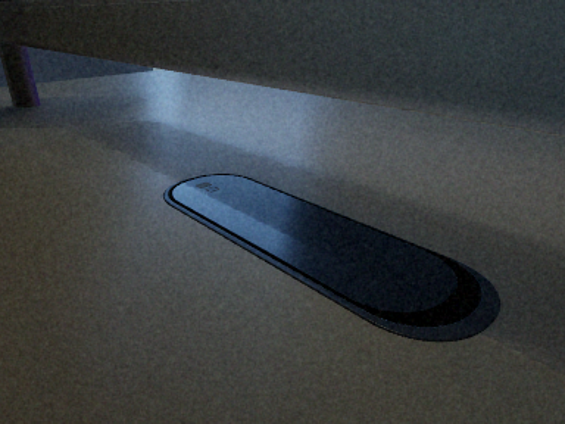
What is the Euclidean distance between the black cable grommet cover at <406, 278> and the spot at pixel <368, 284>?
1.8 centimeters
Let me check the distance from the spot at pixel <295, 220> to the spot at pixel <500, 149>.
A. 6.4 centimeters B. 12.0 centimeters C. 22.3 centimeters D. 3.4 centimeters
C
depth of the spot at pixel <500, 149>
A. 36.8 centimeters B. 20.2 centimeters
A
Find which of the black cable grommet cover at <406, 278> and the spot at pixel <295, 220> lies farther from the camera.
A. the spot at pixel <295, 220> B. the black cable grommet cover at <406, 278>
A
Along the viewing direction, how far away is the spot at pixel <359, 268>?
A. 19.9 centimeters B. 7.8 centimeters C. 4.9 centimeters D. 12.5 centimeters
A
In terms of depth, which comes first from the camera: the spot at pixel <115, 415> or the spot at pixel <368, 284>?
A. the spot at pixel <368, 284> B. the spot at pixel <115, 415>
B
